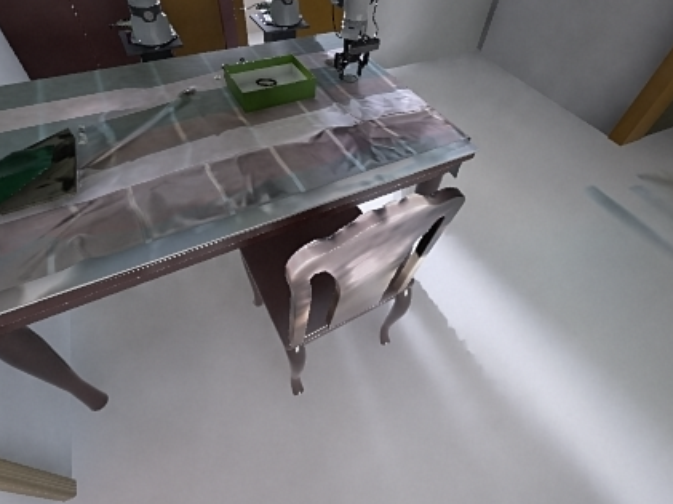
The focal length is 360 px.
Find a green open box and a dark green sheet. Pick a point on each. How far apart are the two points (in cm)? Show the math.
Green open box: pixel (245, 85), depth ~ 138.5 cm
Dark green sheet: pixel (2, 175), depth ~ 90.3 cm
Gap across the image ~ 62.7 cm
Depth gap = 138.5 - 90.3 = 48.2 cm
Total distance = sqrt(gap across the image**2 + depth gap**2) = sqrt(62.7**2 + 48.2**2) = 79.1 cm
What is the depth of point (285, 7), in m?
1.707
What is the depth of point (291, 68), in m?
1.459
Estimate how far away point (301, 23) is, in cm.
181.5
